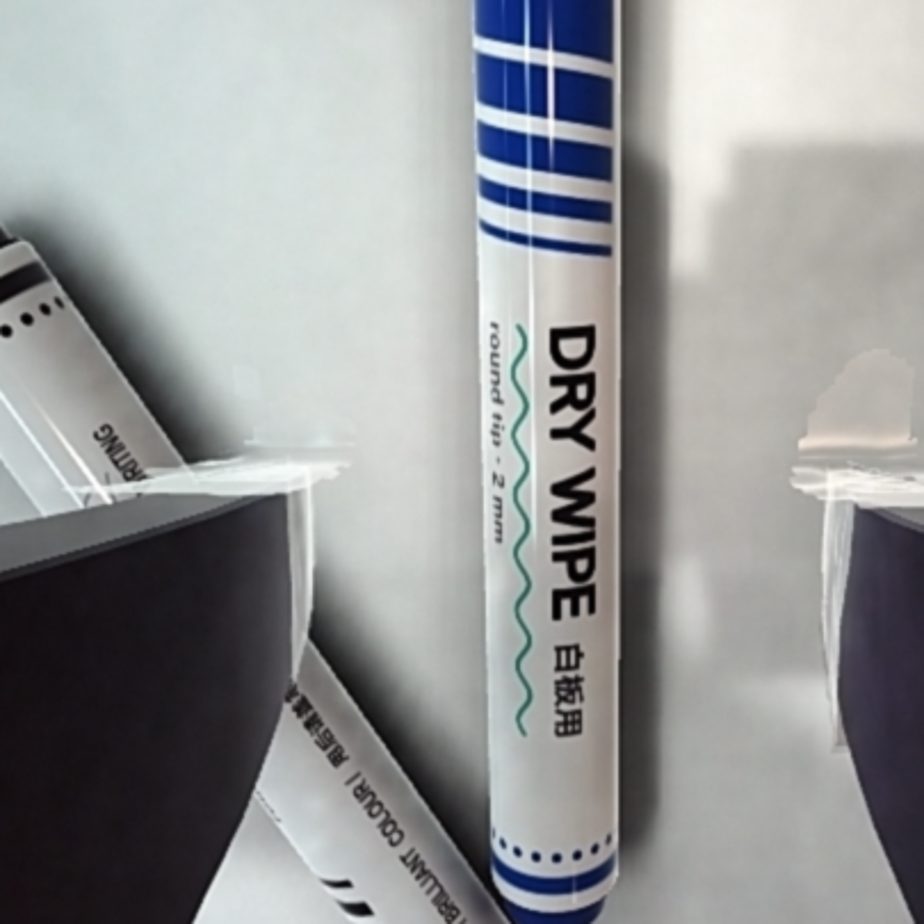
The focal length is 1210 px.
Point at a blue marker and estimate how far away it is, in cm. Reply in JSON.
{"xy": [548, 53], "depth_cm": 11.5}
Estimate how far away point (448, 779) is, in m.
0.153
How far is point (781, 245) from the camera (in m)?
0.135
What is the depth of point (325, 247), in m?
0.135
